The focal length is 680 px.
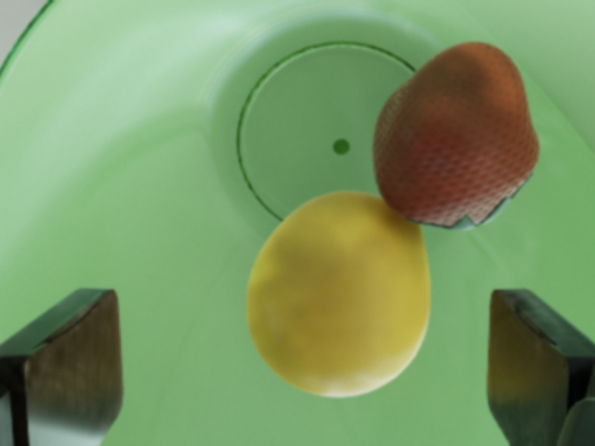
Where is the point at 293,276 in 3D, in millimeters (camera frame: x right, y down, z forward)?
(-1, 14, 179)

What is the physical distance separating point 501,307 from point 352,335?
0.069 meters

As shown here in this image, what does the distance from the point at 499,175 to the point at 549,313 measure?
7.5cm

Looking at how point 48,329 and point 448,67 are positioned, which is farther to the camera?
point 448,67

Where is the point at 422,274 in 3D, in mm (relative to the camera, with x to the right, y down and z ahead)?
(34, 14, 184)

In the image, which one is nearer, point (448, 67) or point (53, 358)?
point (53, 358)

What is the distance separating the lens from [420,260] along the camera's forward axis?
0.184 meters

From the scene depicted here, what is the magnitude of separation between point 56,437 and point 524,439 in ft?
0.212

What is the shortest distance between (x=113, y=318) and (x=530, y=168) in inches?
4.37

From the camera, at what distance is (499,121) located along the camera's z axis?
162 millimetres

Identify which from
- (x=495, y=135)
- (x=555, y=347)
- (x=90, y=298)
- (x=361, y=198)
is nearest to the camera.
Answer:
(x=555, y=347)

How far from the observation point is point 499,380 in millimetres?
110

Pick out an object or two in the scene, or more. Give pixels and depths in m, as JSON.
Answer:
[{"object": "yellow fruit", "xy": [315, 279], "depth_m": 0.177}, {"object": "strawberry", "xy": [457, 121], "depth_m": 0.161}]

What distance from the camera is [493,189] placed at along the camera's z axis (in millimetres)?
169

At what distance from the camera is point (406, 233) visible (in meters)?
0.183

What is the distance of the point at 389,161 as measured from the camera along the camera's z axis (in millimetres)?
175

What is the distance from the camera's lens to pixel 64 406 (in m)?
0.094

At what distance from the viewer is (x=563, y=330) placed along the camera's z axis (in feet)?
0.295
